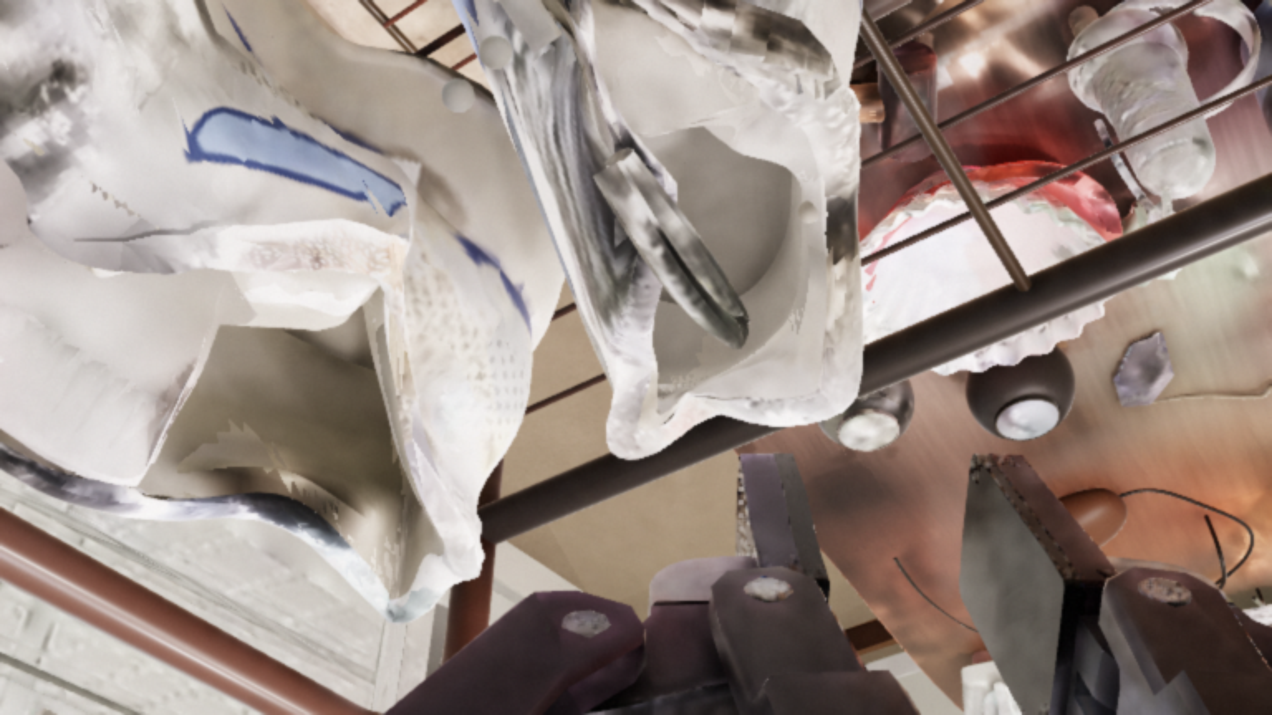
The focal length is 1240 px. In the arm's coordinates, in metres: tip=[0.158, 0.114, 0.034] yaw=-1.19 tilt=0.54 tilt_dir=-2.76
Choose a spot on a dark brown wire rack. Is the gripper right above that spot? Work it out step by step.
Dark brown wire rack: at (1035, 303)
Spot straight below the gripper: (825, 227)
Error right in the picture ~ 0.079 m
Error up in the picture ~ -0.103 m
Picture right, in the arm's axes = (cos(yaw), sin(yaw)) = (cos(-1.19), sin(-1.19)) = (0.372, -0.928)
Picture up, in the arm's axes = (-sin(yaw), cos(yaw)) = (0.928, 0.372)
Move = error right * picture right + error up * picture up = 0.079 * (0.372, -0.928) + (-0.103) * (0.928, 0.372) = (-0.066, -0.112) m
New position = tip + move = (0.158, 0.114) + (-0.066, -0.112) = (0.092, 0.002) m
Length of the move = sqrt((-0.066)**2 + (-0.112)**2) = 0.130 m
Lined up (within 0.02 m)? 0.130 >= 0.02, so no
